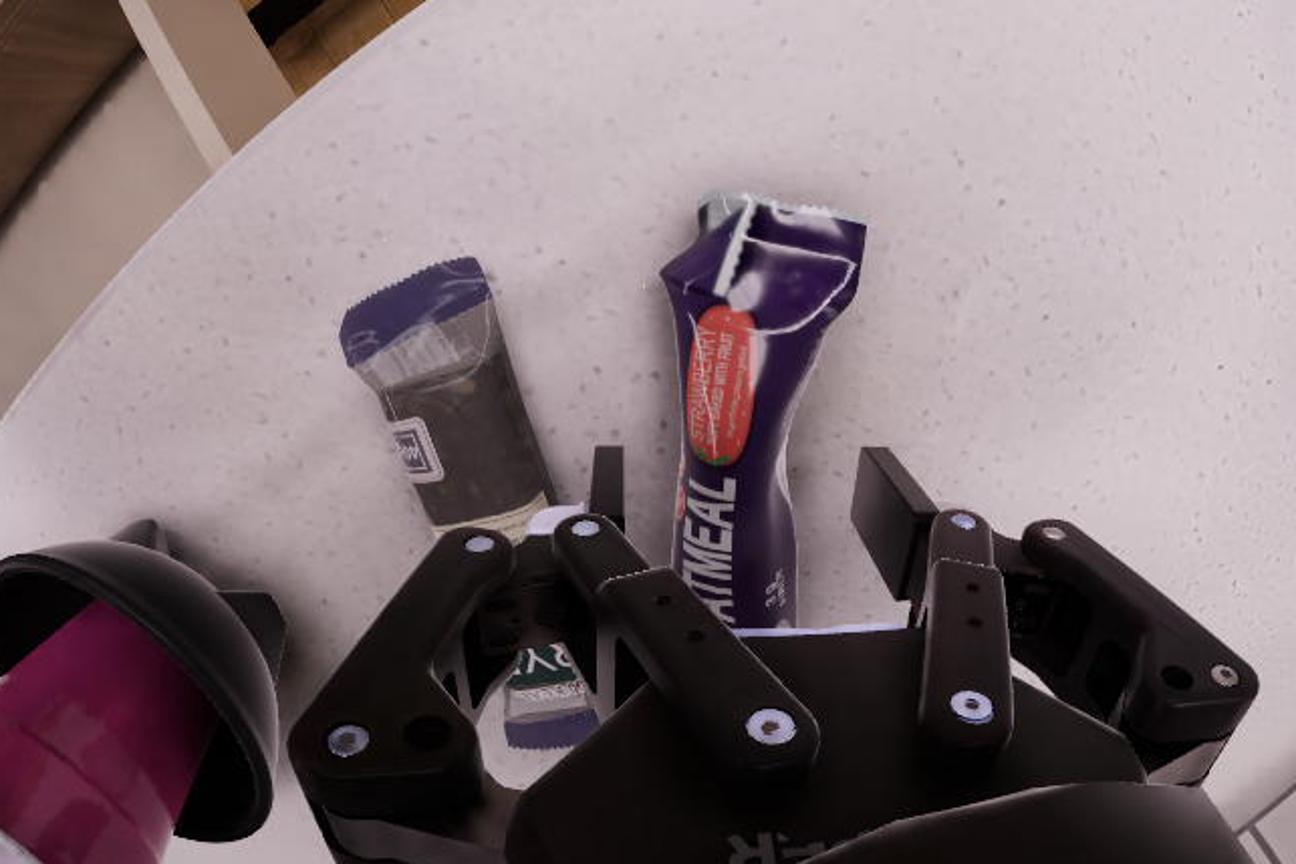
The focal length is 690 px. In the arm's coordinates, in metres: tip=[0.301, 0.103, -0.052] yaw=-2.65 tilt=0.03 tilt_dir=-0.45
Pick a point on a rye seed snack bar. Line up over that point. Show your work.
Rye seed snack bar: at (398, 347)
Where the gripper would land: (730, 444)
Error right in the picture ≈ -0.089 m
Error up in the picture ≈ 0.029 m
Picture right, in the arm's axes = (cos(yaw), sin(yaw)) = (cos(-2.65), sin(-2.65)) = (-0.882, -0.472)
Picture up, in the arm's axes = (-sin(yaw), cos(yaw)) = (0.472, -0.882)
Move = error right × picture right + error up × picture up = -0.089 × (-0.882, -0.472) + 0.029 × (0.472, -0.882) = (0.092, 0.016) m
Goal = tip + move = (0.301, 0.103) + (0.092, 0.016) = (0.393, 0.119) m
Distance to move = √(0.092² + 0.016²) = 0.093 m
Lined up to begin with (within 0.02 m)? 0.093 ≥ 0.02, so no
